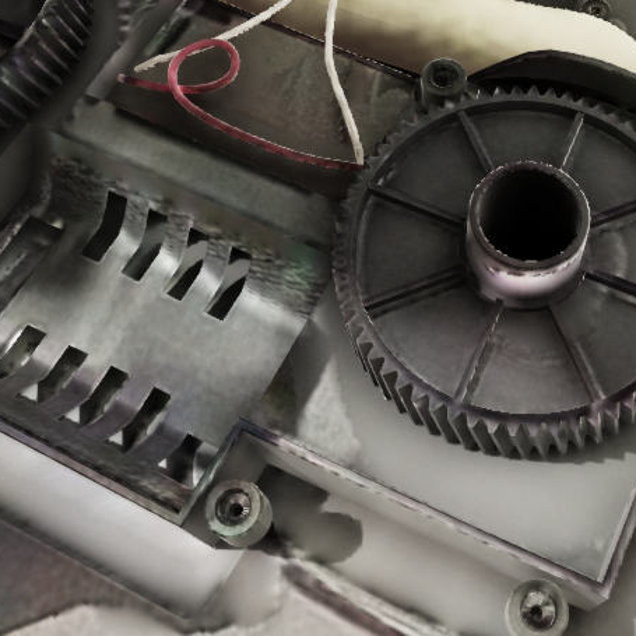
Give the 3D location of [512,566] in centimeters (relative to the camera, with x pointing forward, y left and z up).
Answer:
(15.5, -3.2, -4.0)

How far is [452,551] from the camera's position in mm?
171

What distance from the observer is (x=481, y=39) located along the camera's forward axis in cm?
20.8

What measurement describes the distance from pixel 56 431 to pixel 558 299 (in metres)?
0.091

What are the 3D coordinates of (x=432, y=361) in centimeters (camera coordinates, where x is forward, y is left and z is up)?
(15.2, -1.9, -0.7)

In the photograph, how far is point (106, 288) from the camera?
19.5 centimetres

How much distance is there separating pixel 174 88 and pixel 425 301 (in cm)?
7.8

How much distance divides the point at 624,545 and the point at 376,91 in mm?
106

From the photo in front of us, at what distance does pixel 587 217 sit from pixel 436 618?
0.074 metres

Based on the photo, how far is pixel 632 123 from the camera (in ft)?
0.525

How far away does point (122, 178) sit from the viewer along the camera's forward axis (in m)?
0.193

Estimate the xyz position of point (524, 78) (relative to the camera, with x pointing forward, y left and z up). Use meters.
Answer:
(0.185, -0.043, 0.050)

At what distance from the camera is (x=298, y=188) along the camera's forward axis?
0.182 metres

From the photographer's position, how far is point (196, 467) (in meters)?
0.183

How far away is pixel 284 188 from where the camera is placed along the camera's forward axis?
0.183 m

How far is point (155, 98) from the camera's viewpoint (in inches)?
7.97
